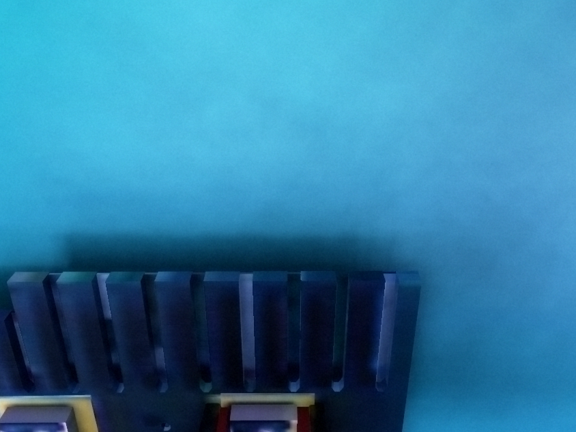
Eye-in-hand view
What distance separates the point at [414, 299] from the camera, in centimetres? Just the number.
11.4
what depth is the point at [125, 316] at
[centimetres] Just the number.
11.5
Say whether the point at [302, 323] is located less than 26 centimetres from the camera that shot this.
Yes
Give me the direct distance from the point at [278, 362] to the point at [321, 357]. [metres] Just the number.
0.010
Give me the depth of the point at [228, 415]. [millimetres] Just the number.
126
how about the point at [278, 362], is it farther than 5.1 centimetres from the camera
Yes
